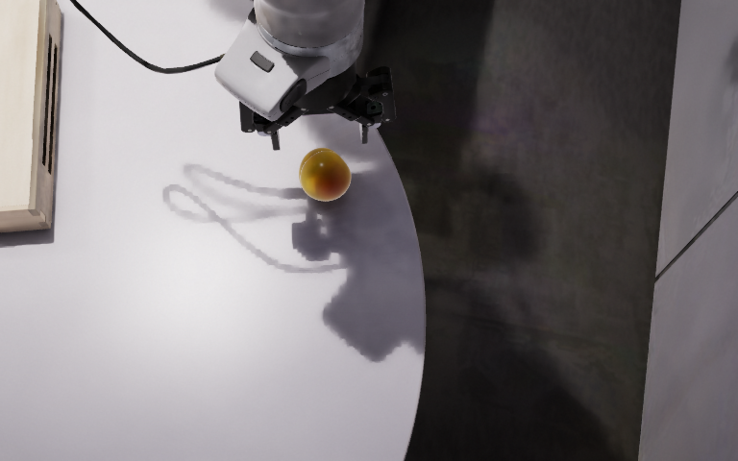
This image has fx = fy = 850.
depth reading for the round yellow-orange fruit located at (333, 179): 0.922 metres
the spot at (654, 324)–the round yellow-orange fruit located at (333, 179) distance: 0.976 metres
the spot at (544, 355) z-depth: 1.668 metres
front-most of the spot at (654, 324), the spot at (248, 131): the spot at (248, 131)
depth to the spot at (131, 3): 1.075 metres
